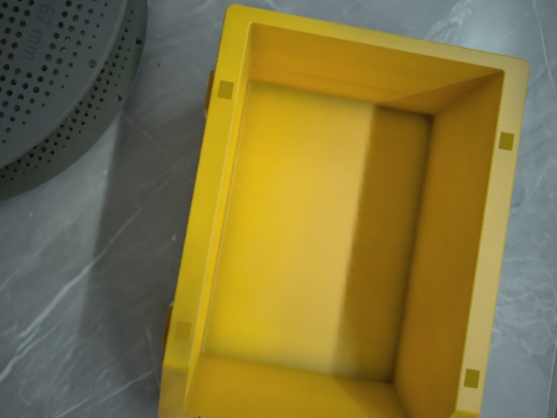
Distance, the surface at column 385, row 395 to the yellow bin at pixel column 368, row 232 in cm?
Answer:
7.8
Length of the straight line joining the surface at column 38, row 30 and the surface at column 450, row 411 in cm?
Answer:
21.8
Along the optical axis, what's the offset from the surface at column 450, row 411 to the yellow bin at pixel column 368, row 232 in cm?
Answer:
7.5
Say the depth of the surface at column 270, row 297. [cm]
Answer:
32.5
